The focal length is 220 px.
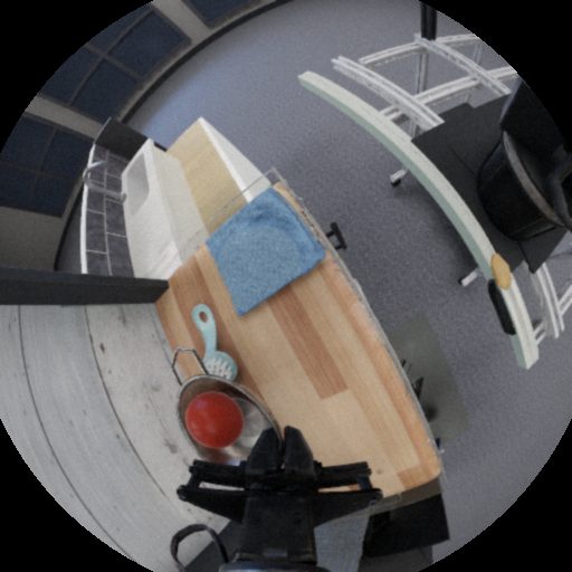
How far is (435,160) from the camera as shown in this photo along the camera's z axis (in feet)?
0.491

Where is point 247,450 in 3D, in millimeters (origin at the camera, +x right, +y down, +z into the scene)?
(-33, 140, 146)

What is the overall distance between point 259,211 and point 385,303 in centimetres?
64.4

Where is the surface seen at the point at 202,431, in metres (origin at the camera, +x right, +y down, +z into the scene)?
(-0.056, 0.098, 0.115)

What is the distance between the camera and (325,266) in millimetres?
200

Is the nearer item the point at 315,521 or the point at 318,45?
the point at 315,521

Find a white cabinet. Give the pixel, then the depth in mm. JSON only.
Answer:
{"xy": [229, 163], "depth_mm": 393}

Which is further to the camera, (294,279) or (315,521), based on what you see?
(294,279)

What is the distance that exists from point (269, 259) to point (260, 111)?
122.3cm

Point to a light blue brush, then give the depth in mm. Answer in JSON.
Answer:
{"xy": [212, 358], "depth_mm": 221}

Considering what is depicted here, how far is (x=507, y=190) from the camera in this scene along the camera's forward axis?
0.091 m

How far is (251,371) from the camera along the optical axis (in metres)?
0.224

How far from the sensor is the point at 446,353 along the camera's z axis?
62.0cm

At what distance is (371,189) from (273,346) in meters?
0.767

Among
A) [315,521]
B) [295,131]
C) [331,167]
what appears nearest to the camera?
[315,521]

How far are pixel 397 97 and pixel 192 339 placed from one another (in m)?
0.396

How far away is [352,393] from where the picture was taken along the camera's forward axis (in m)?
0.185

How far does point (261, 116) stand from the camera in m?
0.943

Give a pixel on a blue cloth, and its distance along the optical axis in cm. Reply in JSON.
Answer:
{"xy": [254, 232], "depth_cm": 22.1}

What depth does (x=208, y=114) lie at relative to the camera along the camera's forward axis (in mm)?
1110
